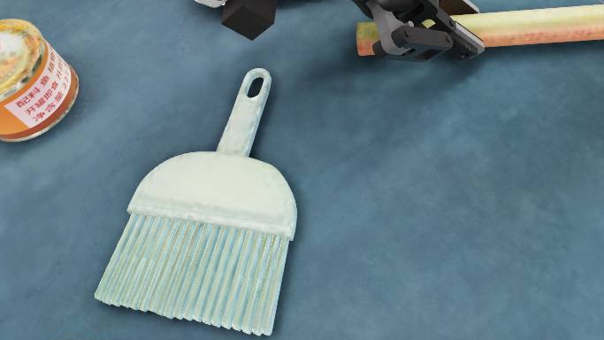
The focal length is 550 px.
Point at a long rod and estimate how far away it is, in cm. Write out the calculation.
Location: (553, 23)
Opposite edges: (564, 7), (567, 41)
Span in the image = √((567 − 564)² + (41 − 7)²) = 34 px
Real span ≈ 2.6 cm
Depth = focal length × real span / span in the image = 550 × 2.6 / 34 = 42.1 cm
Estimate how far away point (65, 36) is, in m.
0.506
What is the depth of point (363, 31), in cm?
42.8
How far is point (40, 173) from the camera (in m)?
0.428
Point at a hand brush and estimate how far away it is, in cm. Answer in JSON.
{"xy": [169, 254], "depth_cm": 36.6}
